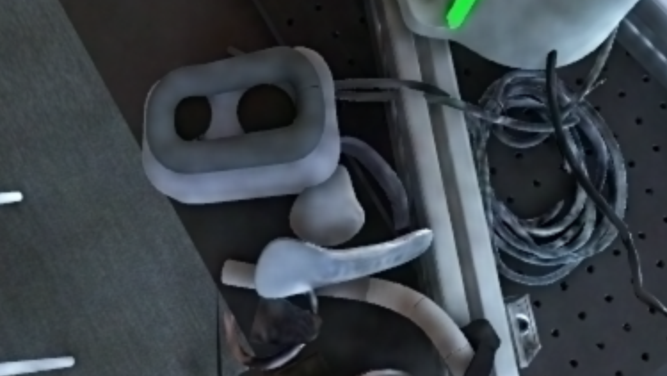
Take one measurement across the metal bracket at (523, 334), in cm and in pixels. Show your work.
Physical span ≈ 4.3 cm
Endpoints: (515, 296), (529, 362)
Apparent span = √((529 − 515)² + (362 − 296)²) = 67 px
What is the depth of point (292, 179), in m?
0.247
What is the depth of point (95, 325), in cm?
109.3
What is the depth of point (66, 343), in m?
1.085
